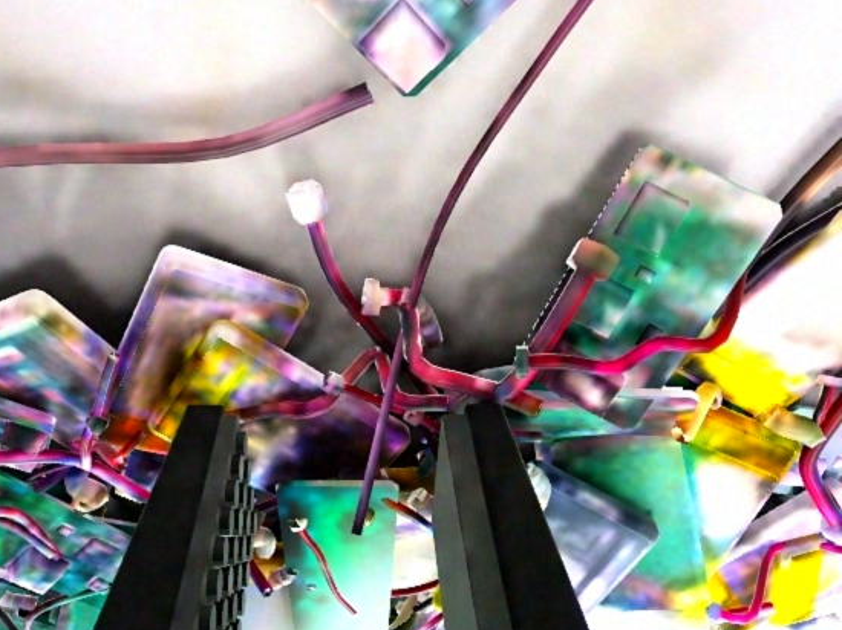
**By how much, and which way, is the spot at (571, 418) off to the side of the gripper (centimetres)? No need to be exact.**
Just about 3 centimetres right.

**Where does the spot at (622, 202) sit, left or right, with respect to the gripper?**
Easy: right.

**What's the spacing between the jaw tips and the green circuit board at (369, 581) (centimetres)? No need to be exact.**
That's about 3 centimetres.

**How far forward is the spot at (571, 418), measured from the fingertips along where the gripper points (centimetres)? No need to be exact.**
Still 1 centimetre.

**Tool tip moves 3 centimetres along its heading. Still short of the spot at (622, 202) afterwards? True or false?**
False

